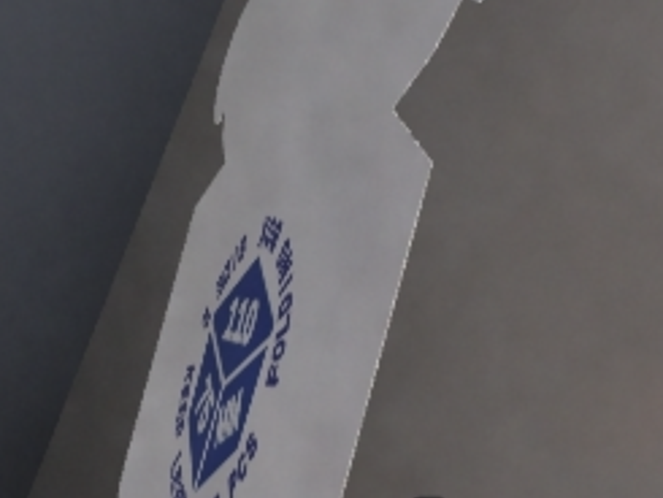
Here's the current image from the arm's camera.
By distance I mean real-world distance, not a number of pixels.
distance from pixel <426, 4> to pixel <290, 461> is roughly 87 millimeters
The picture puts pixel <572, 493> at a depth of 2009 millimeters.
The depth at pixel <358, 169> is 221 millimeters.
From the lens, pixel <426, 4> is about 213 millimeters away.
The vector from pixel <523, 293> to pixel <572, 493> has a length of 354 millimeters.
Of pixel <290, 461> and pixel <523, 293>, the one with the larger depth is pixel <523, 293>.
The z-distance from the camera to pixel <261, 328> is 250 millimeters.
